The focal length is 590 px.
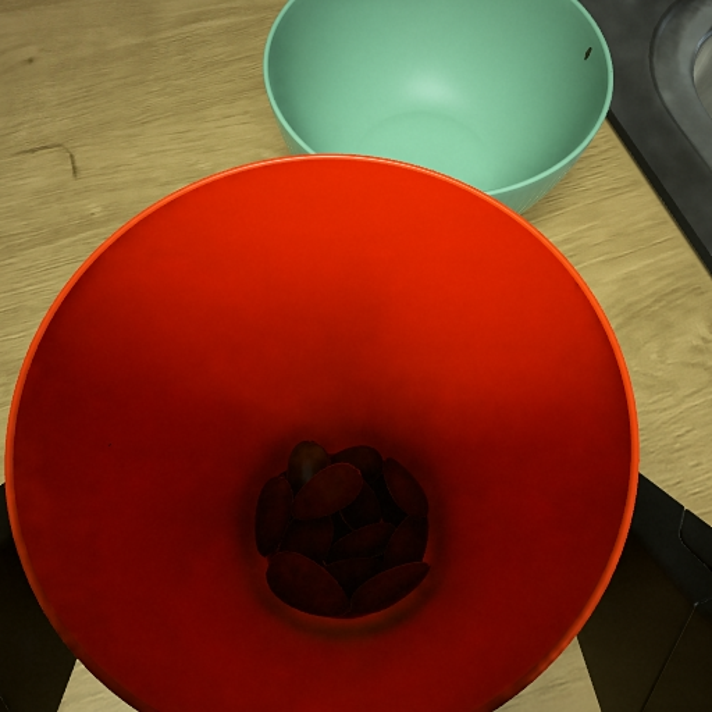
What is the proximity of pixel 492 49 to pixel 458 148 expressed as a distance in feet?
0.166

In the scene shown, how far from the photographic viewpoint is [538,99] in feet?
0.969

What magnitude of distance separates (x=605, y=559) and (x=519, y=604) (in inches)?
0.96

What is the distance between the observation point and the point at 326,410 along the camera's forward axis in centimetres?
17.6

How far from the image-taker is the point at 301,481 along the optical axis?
0.574 ft

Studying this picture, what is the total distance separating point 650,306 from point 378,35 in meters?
0.192

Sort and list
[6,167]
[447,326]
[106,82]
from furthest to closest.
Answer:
1. [106,82]
2. [6,167]
3. [447,326]

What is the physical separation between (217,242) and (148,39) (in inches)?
12.54

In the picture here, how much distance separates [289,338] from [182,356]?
0.028 meters

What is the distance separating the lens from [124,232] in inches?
3.46

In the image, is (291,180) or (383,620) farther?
(383,620)

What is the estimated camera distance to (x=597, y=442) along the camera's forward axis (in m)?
0.085

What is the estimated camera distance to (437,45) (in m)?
0.312

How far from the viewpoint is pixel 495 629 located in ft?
0.299

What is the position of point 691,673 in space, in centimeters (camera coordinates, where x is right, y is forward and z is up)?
(3.9, 6.9, -3.7)

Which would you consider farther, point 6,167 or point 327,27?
point 6,167

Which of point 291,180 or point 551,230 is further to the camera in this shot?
point 551,230

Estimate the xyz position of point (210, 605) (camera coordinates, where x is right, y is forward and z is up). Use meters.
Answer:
(-0.030, 0.121, -0.051)

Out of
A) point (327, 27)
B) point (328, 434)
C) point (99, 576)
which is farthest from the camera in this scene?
point (327, 27)

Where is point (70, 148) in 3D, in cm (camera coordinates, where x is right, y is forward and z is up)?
(-15.5, 32.1, 11.2)

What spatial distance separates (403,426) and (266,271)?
74 mm

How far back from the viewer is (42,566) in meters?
0.072

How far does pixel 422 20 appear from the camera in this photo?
30.4 cm
